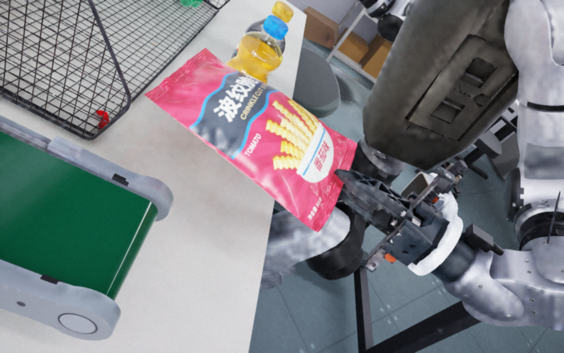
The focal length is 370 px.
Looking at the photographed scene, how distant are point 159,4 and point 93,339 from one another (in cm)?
57.8

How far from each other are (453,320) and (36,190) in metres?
1.062

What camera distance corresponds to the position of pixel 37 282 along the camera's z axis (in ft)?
0.655

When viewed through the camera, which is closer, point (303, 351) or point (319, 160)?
point (319, 160)

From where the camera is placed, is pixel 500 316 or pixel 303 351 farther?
pixel 303 351

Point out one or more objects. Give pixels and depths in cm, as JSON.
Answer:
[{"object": "black wire rack", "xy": [64, 127], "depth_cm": 36.1}, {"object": "red chip bag", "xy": [262, 147], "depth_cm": 30.2}]

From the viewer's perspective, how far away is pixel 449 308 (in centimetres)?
103.0

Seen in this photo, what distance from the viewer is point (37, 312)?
8.13 inches

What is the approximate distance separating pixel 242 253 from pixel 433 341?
36.50 inches

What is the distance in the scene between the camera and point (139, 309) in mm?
294

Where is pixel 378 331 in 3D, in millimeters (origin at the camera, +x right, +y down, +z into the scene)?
(400, 645, 1519)

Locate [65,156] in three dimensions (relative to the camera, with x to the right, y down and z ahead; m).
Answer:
(-0.156, -0.015, 0.264)

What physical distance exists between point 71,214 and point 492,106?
45.3 centimetres

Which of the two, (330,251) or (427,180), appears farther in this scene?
(330,251)

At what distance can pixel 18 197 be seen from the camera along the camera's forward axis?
0.741 feet

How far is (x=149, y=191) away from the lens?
0.278 meters

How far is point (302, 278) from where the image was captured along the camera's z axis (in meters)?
1.477

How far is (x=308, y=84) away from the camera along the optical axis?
5.347 ft
